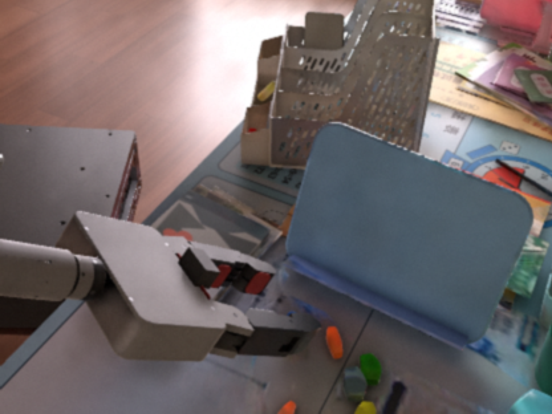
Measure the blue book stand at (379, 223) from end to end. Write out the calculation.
Actual size ≈ 30.8 cm
Endpoints: (300, 190), (509, 279)
Apparent size = √((509 - 300)² + (279 - 190)²) = 227 px
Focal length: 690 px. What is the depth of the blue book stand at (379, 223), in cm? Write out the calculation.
Depth = focal length · actual size / apparent size = 690 · 30.8 / 227 = 93.6 cm
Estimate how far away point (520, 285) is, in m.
1.00
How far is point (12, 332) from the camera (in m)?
1.49
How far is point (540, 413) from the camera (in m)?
0.81
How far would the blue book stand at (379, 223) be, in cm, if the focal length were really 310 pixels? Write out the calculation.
Depth = focal length · actual size / apparent size = 310 · 30.8 / 227 = 42.1 cm
